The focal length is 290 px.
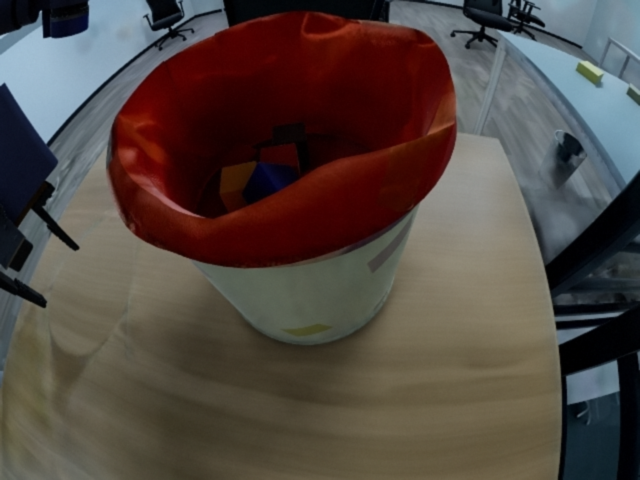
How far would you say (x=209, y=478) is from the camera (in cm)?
19.5

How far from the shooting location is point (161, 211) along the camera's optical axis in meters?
0.108

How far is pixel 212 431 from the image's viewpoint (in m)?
0.222

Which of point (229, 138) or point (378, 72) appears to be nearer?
point (378, 72)

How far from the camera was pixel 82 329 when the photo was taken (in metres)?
0.280

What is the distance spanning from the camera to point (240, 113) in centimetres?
22.5

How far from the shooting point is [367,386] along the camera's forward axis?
0.241 m

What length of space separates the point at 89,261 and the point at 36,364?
0.636ft

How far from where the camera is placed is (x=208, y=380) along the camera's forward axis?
0.251 meters

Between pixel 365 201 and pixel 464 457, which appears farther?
pixel 464 457

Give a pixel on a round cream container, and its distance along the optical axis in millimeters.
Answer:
[313,277], 139 millimeters

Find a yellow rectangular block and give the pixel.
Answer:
(593, 78)

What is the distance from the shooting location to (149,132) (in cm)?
14.7

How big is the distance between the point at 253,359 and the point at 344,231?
0.213m

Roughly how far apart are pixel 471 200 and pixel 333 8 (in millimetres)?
713

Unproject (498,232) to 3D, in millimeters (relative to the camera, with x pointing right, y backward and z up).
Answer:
(230, -318, 10)

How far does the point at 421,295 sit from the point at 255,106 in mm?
247

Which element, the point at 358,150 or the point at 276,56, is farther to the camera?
the point at 358,150

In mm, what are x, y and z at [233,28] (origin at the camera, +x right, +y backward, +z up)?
(-58, -149, 142)
